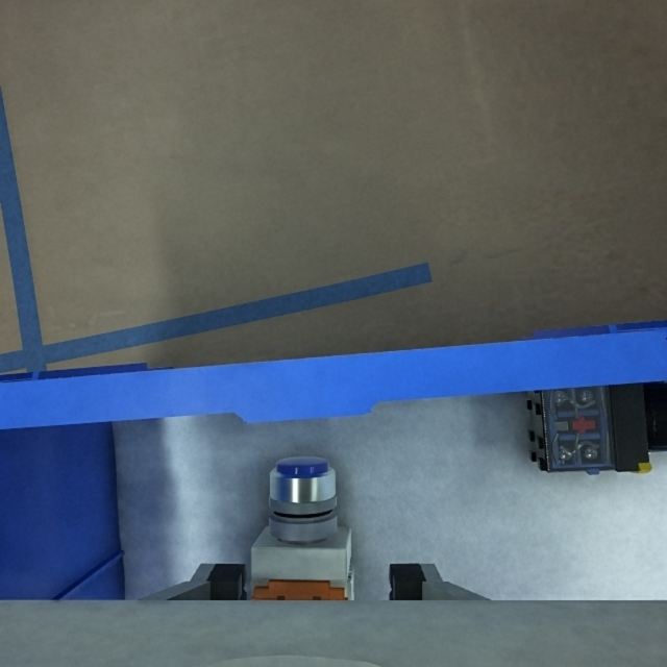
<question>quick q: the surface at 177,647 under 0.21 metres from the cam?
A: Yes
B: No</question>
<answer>A</answer>
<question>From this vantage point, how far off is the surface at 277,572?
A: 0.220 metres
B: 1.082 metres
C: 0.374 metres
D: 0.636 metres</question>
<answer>A</answer>
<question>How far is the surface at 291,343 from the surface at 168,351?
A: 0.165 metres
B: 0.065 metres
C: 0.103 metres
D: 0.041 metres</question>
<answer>B</answer>
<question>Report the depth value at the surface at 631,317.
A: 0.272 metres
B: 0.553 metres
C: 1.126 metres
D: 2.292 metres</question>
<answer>A</answer>
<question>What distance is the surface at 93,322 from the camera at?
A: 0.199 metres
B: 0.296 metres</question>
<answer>B</answer>
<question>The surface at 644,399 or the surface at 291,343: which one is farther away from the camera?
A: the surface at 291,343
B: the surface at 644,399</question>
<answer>A</answer>
